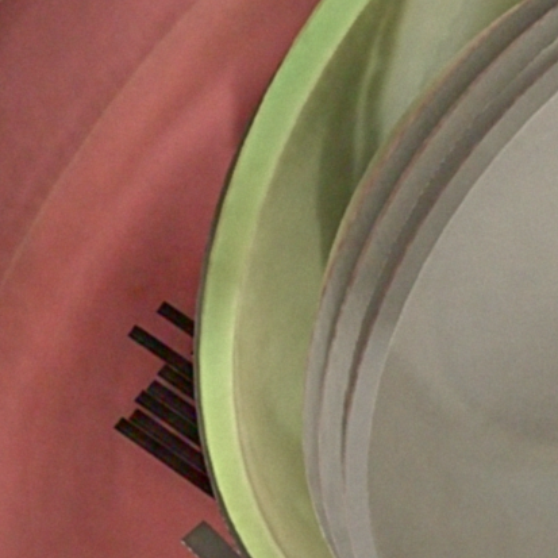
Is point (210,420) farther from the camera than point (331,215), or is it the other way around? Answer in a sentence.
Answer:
Of point (210,420) and point (331,215), the one farther from the camera is point (331,215).
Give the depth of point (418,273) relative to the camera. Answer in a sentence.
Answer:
The camera's distance to point (418,273) comes out to 12.4 centimeters.
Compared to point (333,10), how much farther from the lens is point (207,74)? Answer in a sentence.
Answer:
The offset in depth of point (207,74) relative to point (333,10) is 4.3 centimeters.
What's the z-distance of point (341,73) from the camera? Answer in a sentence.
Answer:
Point (341,73) lies at roughly 15.9 centimeters from the camera.
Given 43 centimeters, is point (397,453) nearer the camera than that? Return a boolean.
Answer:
true
